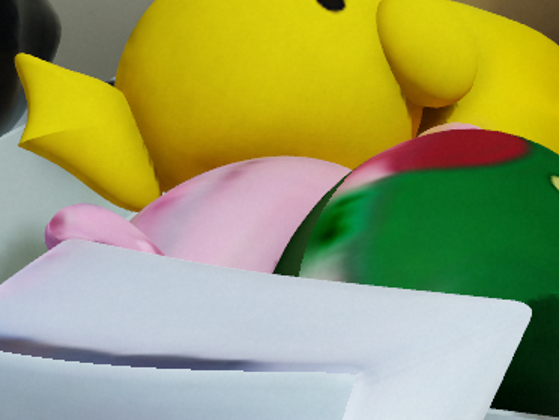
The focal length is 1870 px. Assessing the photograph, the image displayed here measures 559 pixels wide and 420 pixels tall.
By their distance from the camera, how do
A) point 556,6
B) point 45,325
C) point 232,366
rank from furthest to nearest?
1. point 556,6
2. point 45,325
3. point 232,366

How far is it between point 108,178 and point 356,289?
0.430 ft

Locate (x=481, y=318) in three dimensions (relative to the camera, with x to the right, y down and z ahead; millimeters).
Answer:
(30, 16, 272)

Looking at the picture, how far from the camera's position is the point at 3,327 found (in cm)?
28.0

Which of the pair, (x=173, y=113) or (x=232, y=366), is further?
(x=173, y=113)

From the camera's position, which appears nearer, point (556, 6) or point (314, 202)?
point (314, 202)

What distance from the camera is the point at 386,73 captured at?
16.48 inches

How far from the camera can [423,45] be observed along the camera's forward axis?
0.417 metres

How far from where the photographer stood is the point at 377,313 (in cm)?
27.7

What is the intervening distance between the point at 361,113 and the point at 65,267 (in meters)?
0.124

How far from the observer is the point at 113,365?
262mm

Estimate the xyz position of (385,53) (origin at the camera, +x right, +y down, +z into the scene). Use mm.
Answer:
(24, -35, 418)

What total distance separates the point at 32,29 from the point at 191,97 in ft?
0.693

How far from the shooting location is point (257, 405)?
0.251 metres

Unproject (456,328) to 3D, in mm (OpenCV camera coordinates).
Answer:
(25, 17, 266)

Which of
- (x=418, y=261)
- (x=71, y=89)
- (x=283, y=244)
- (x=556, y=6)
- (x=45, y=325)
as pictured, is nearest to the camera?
(x=45, y=325)

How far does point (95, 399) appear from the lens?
264 millimetres

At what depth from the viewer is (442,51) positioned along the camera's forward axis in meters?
0.419

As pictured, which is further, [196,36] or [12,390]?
[196,36]

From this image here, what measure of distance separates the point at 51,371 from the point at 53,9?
379 mm

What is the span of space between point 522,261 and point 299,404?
104 mm

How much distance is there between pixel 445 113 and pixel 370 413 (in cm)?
19.6

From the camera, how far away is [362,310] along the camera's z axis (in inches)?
11.00
